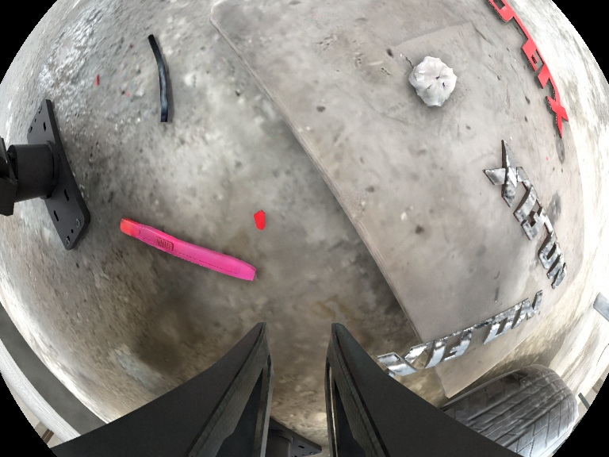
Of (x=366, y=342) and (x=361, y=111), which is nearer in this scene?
(x=361, y=111)

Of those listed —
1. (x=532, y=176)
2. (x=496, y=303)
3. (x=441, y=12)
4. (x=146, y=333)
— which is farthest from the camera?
(x=146, y=333)

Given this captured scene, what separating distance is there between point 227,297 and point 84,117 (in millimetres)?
250

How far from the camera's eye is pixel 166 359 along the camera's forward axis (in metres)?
0.211

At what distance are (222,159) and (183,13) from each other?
6.34 inches

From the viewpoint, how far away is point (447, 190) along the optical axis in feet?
0.441

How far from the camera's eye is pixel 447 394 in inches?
7.49

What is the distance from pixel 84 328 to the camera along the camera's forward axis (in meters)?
0.207

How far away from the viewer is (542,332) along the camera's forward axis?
0.228 m

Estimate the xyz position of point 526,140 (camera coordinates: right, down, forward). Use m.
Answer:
(0.192, -0.076, 0.124)

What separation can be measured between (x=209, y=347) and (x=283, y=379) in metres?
0.086

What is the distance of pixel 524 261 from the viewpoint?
5.91 inches

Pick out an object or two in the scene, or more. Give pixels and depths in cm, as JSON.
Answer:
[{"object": "silver letter strip", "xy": [540, 219], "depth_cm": 13.3}, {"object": "pink utility knife", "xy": [195, 255], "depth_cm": 17.6}, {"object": "thin black stick", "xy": [162, 70], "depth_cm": 13.9}]

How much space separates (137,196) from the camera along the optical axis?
0.554 ft

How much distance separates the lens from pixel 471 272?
15.0cm

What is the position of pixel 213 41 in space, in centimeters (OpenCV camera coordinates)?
(-7.6, -15.7, 14.0)

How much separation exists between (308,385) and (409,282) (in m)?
0.170

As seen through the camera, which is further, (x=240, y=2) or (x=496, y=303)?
(x=496, y=303)
